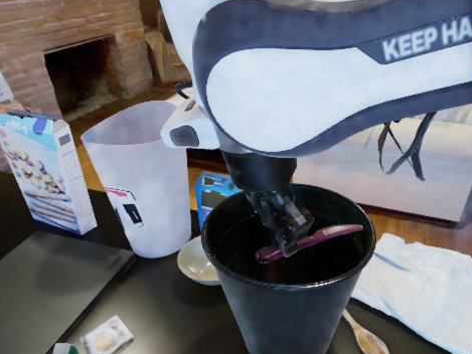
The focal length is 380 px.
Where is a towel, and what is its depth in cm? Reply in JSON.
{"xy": [422, 275], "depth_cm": 85.1}
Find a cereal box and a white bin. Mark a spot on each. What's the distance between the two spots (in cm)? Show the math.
Cereal box: pixel (47, 191), depth: about 97.3 cm
White bin: pixel (126, 150), depth: about 73.8 cm
Difference in the image plane: about 31.0 cm
Depth difference = 97.3 - 73.8 = 23.5 cm
Distance = sqrt(difference in the image plane^2 + depth difference^2) = sqrt(31.0^2 + 23.5^2) = 38.9 cm
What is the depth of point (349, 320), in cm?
78.1
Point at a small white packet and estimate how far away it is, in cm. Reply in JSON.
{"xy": [100, 346], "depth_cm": 72.6}
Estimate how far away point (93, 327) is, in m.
0.767
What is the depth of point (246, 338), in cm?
67.1
